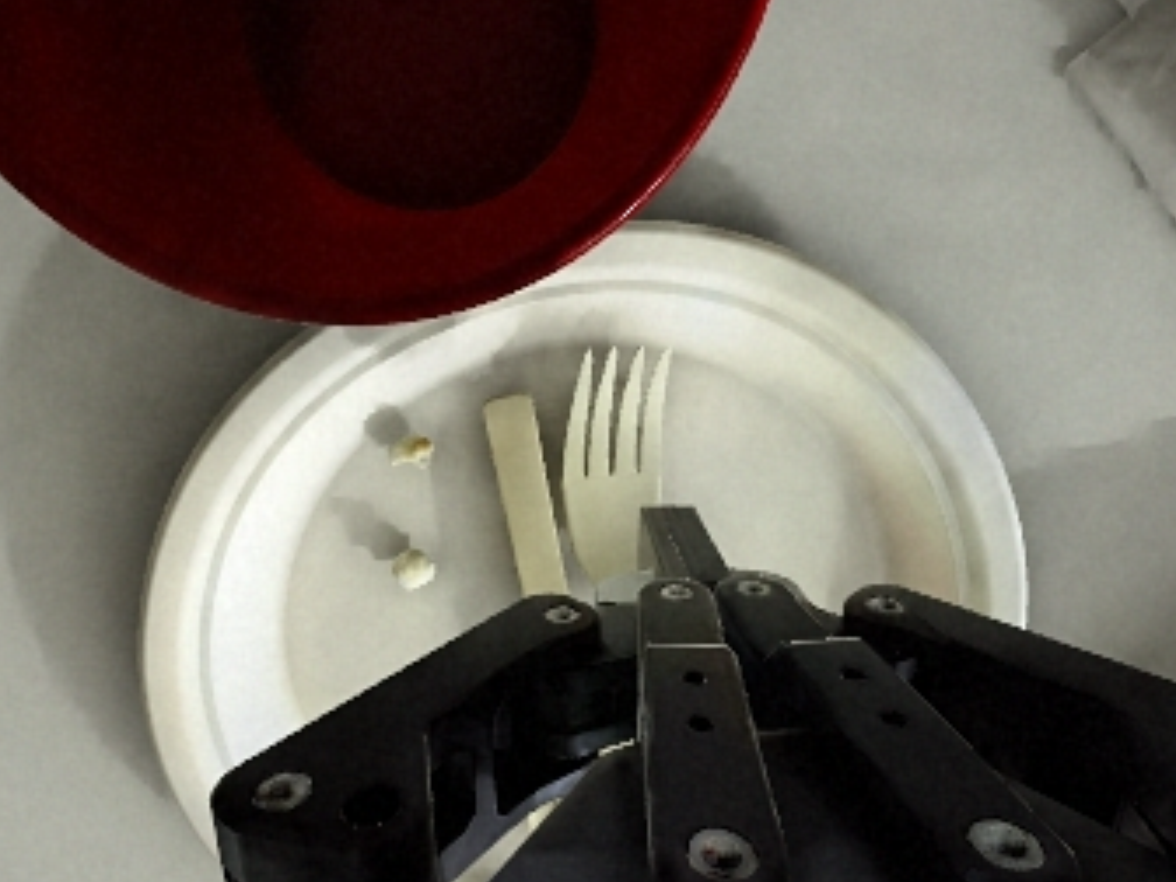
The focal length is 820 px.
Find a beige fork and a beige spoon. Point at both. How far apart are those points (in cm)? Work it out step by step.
Beige fork: at (617, 519), depth ≈ 20.4 cm
Beige spoon: at (537, 551), depth ≈ 20.0 cm
Gap in the image plane ≈ 2.1 cm
Depth gap = 20.4 − 20.0 = 0.4 cm
Straight-line distance = √(gap in the image plane² + depth gap²) = √(2.1² + 0.4²) = 2.1 cm
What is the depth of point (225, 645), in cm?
20.5
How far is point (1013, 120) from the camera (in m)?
0.187
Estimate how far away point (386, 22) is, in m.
0.168
